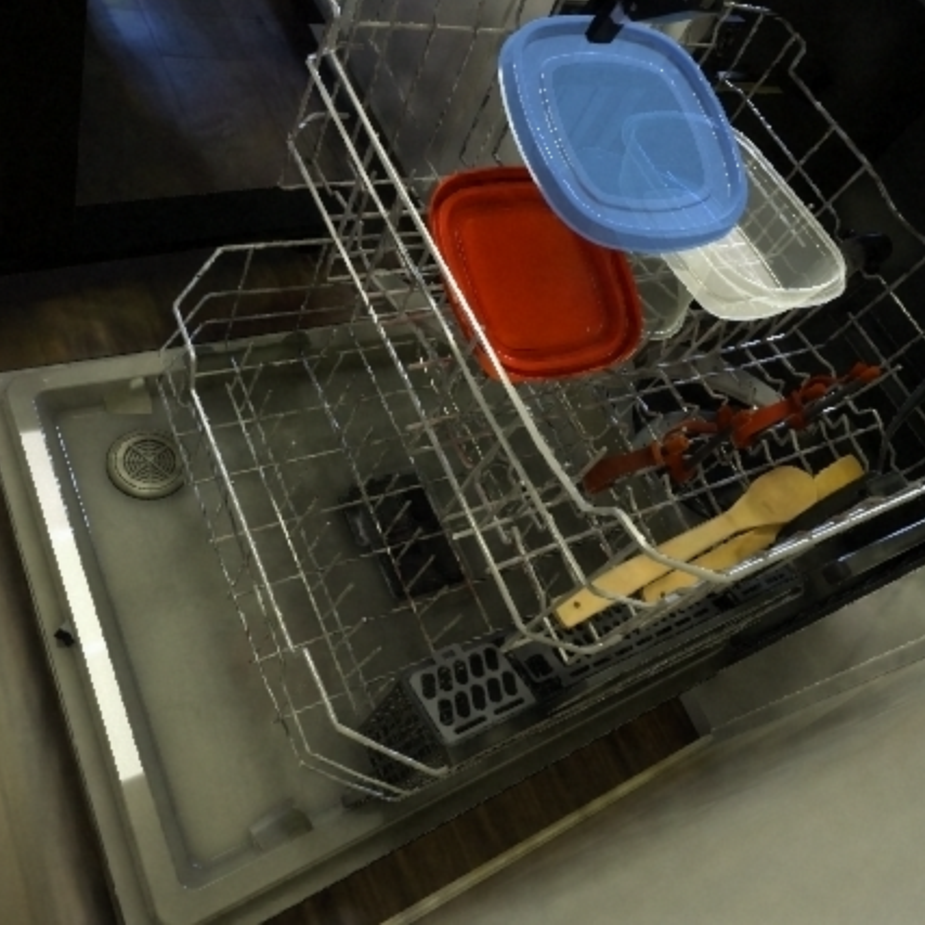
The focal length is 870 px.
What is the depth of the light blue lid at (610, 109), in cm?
58.7
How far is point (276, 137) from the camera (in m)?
1.519
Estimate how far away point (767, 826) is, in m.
0.454
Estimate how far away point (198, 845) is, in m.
0.763
